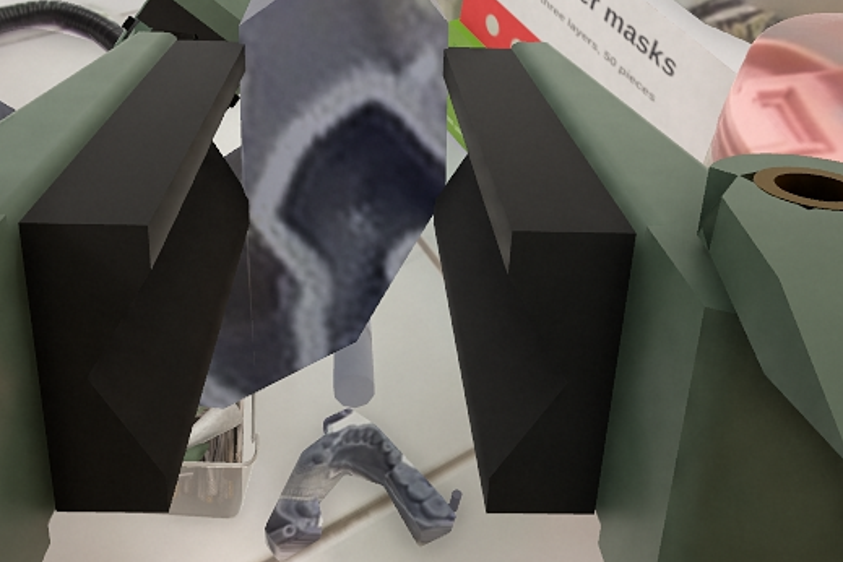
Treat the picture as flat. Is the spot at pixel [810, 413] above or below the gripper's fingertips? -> Below.
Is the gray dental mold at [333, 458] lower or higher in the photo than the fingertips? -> Lower.
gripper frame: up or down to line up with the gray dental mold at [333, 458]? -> Down.
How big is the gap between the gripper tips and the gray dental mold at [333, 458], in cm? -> ~33.8 cm.
